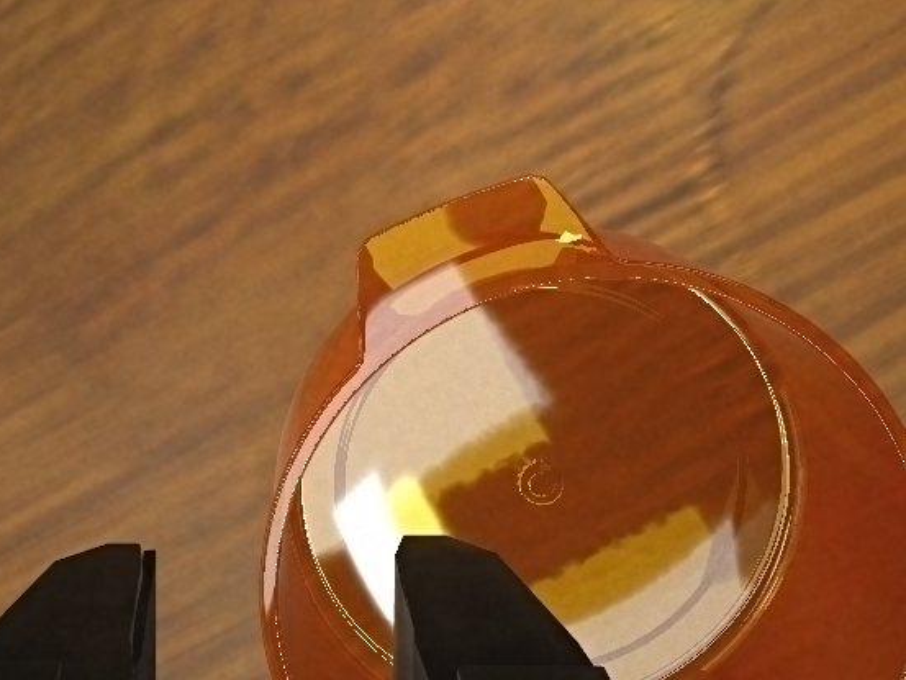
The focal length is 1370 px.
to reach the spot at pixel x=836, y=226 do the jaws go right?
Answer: yes
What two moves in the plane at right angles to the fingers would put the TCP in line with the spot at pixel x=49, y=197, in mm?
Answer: left by 33 mm, up by 46 mm
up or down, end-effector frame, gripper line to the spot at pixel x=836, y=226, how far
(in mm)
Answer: up by 42 mm
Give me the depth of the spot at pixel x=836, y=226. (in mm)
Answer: roughly 203 mm
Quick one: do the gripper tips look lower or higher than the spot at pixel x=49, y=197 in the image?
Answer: lower
